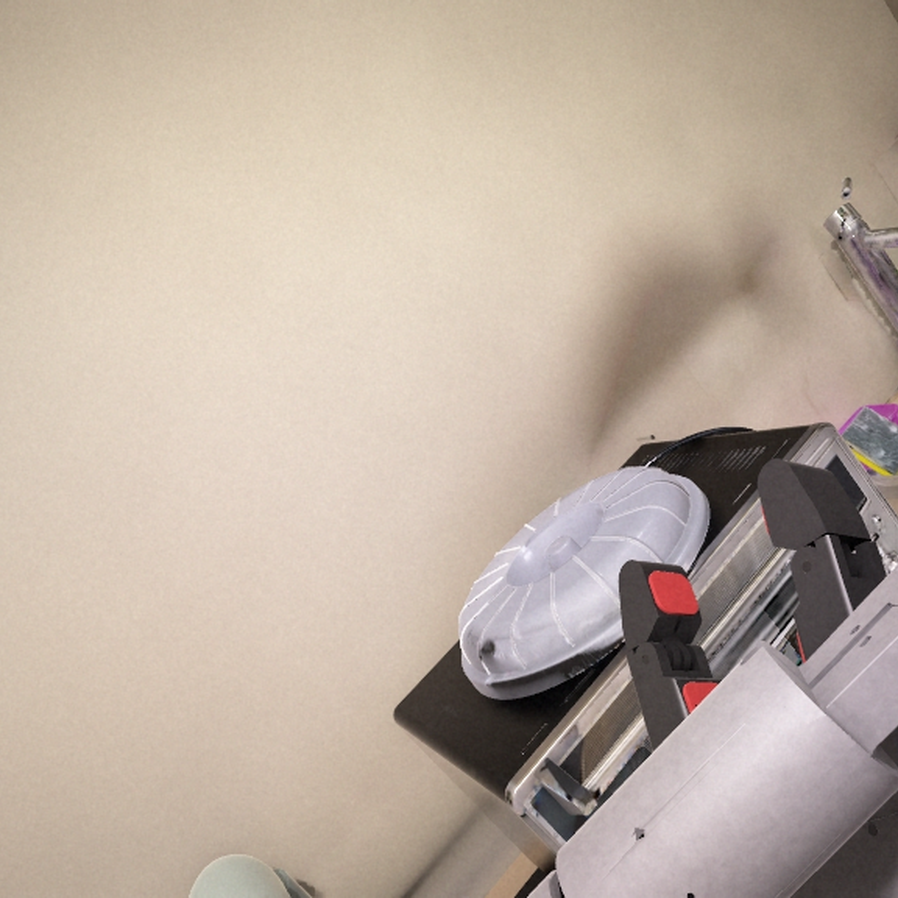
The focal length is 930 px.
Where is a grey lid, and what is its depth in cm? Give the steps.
Position in the image: (541, 625)
Opposite edges: (473, 684), (681, 476)
Span in the image = √((681 − 473)² + (684 − 476)²) = 294 px
Actual span ≈ 28.0 cm
Distance = focal length × actual span / span in the image = 930 × 28.0 / 294 = 88.6 cm
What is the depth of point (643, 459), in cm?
112.7
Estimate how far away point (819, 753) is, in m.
0.331
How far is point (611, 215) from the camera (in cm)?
126.0
